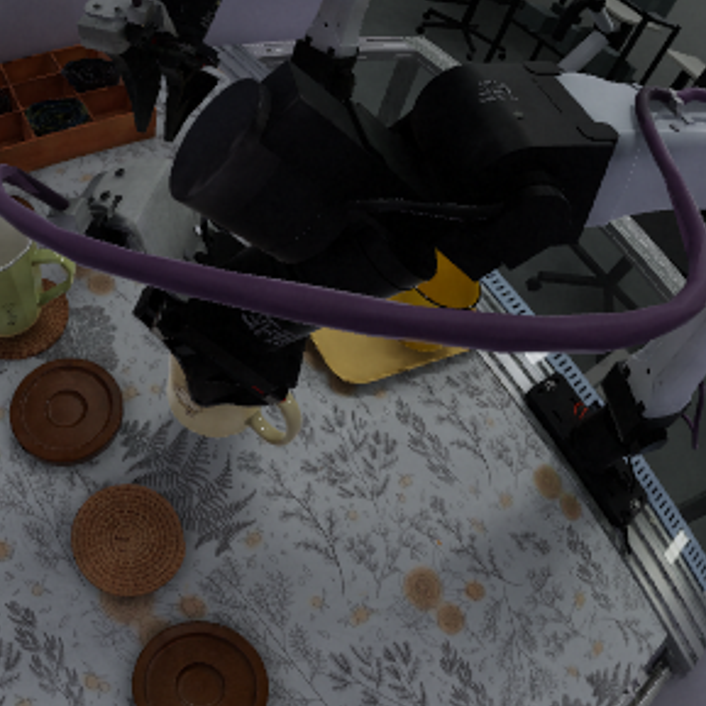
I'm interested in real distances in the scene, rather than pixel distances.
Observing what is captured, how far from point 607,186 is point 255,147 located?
146mm

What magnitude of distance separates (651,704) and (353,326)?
69.1 centimetres

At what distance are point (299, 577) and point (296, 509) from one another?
0.210 feet

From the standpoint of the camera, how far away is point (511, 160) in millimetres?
196

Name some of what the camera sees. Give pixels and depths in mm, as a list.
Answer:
- woven tan coaster (125, 560): 412 mm

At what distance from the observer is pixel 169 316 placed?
0.27 metres

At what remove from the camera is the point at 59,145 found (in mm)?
629

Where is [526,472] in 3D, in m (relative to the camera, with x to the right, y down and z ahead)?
(0.195, 0.129, 0.592)

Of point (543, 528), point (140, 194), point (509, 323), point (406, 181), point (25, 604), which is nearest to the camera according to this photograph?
point (509, 323)

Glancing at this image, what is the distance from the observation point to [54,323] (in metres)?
0.51

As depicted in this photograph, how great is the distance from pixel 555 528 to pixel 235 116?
53.4 centimetres

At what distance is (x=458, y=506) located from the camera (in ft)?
1.78

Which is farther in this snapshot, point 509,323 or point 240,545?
point 240,545

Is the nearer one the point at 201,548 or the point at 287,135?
the point at 287,135

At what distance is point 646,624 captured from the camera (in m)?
0.53

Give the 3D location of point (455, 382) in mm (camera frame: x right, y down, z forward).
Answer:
(117, 32, 631)

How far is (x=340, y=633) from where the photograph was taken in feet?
1.44

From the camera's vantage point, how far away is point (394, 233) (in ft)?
0.76
